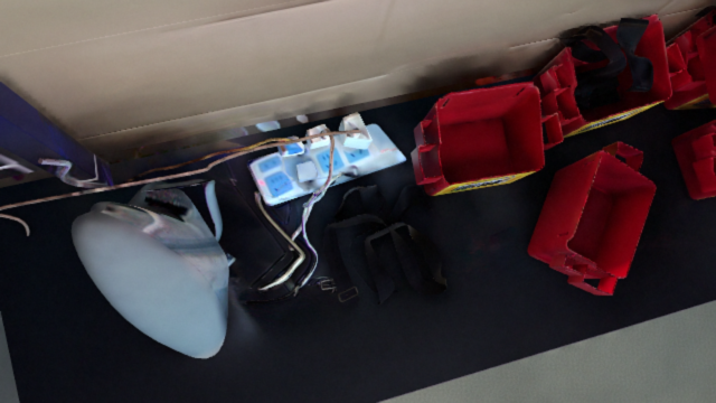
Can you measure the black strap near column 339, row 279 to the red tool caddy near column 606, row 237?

approximately 424 mm

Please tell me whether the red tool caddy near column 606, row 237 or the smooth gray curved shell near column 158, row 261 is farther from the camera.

the red tool caddy

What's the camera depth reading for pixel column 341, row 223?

approximately 947 mm

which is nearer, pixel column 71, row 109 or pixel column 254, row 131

pixel column 71, row 109

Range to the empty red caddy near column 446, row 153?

approximately 1005 mm

